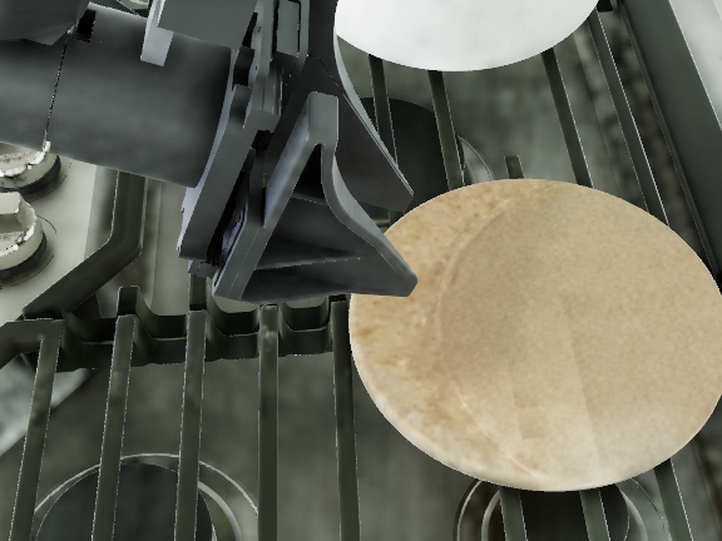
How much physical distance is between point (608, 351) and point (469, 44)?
0.671 ft

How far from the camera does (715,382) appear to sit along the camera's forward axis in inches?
19.29

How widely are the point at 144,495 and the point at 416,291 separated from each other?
0.16m

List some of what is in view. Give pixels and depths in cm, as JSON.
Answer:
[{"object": "brown round board", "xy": [500, 381], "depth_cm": 49.4}, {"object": "black stove grate", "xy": [39, 348], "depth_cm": 53.4}]

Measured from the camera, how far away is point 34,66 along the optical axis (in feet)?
1.21

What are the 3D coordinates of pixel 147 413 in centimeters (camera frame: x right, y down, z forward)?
(-11.3, 7.6, 57.6)

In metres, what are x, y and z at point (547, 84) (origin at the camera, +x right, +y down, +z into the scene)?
(0.128, -0.128, 0.738)

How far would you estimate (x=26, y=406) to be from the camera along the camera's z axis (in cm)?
57.3

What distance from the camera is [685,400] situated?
0.48m

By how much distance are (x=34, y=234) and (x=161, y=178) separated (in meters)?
0.21

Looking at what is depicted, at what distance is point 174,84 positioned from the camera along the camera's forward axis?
381 mm

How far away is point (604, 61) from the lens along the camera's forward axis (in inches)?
25.72

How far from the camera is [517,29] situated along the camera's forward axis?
1.992 ft

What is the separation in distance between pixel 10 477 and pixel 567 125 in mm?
356

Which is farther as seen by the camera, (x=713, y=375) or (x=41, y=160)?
(x=41, y=160)

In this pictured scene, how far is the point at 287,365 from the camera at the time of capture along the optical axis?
1.949ft

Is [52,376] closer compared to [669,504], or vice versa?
[669,504]

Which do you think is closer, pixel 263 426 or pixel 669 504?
pixel 669 504
